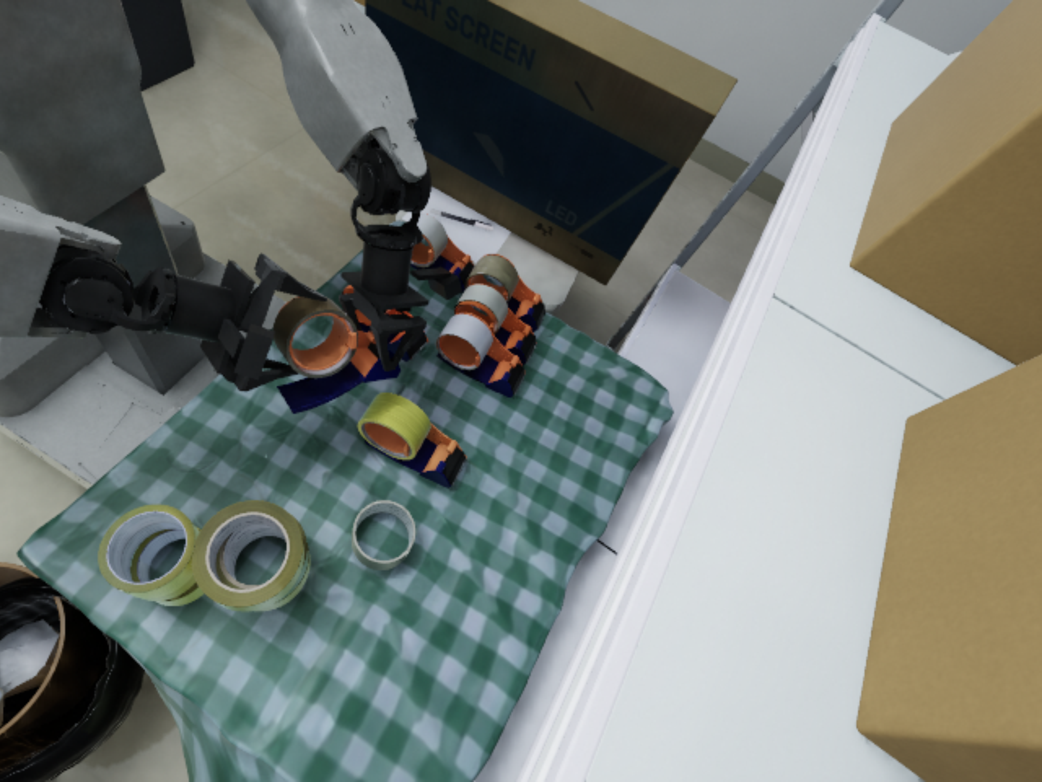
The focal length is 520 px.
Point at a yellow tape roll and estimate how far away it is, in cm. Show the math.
Pixel: (404, 414)
Endpoints: (367, 409), (423, 442)
Apparent size = sqrt((423 - 367)^2 + (442 - 409)^2) = 65 px
Real size: about 9.1 cm
Depth = focal length * real size / apparent size = 520 * 9.1 / 65 = 72.8 cm
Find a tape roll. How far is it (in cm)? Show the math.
Pixel: (168, 514)
Endpoints: (148, 505), (148, 597)
Apparent size = 597 - 505 = 92 px
Real size: about 9.6 cm
Depth = focal length * real size / apparent size = 520 * 9.6 / 92 = 54.3 cm
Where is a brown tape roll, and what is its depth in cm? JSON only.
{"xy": [310, 308], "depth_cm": 57.9}
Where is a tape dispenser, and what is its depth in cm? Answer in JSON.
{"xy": [354, 375], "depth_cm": 66.4}
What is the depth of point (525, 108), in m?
0.891
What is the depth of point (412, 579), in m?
0.708
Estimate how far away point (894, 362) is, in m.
0.405
